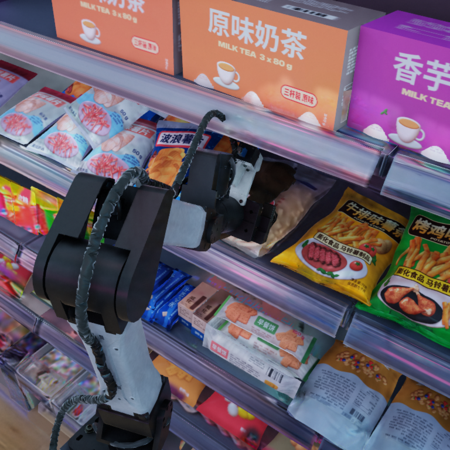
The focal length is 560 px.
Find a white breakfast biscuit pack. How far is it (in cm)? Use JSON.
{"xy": [233, 350], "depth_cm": 114.0}
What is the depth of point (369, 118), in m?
0.731
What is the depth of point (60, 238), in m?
0.498
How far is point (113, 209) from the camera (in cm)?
45.0
